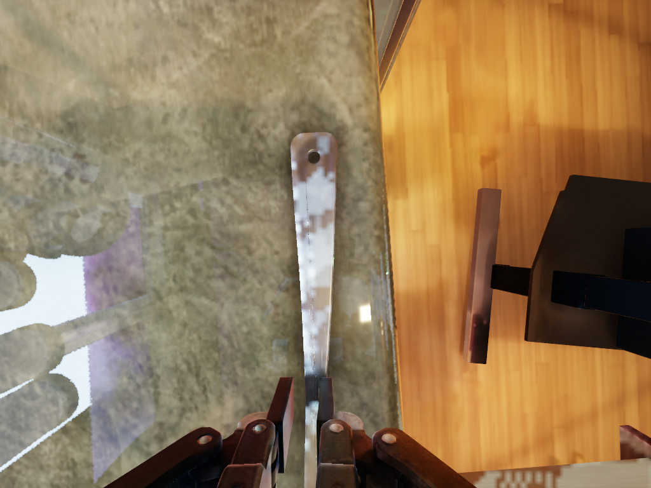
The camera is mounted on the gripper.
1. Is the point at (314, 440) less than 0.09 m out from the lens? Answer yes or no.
No
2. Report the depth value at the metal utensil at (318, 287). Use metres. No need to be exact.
Estimated at 0.15 m.
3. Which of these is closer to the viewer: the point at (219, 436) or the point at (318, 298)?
Should be the point at (219, 436).
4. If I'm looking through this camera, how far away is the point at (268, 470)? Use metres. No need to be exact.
About 0.09 m.
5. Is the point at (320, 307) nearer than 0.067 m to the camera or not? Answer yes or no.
No
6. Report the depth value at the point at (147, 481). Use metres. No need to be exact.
The depth is 0.09 m.
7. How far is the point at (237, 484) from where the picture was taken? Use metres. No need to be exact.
Roughly 0.08 m.
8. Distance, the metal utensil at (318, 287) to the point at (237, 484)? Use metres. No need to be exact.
0.09 m or so.
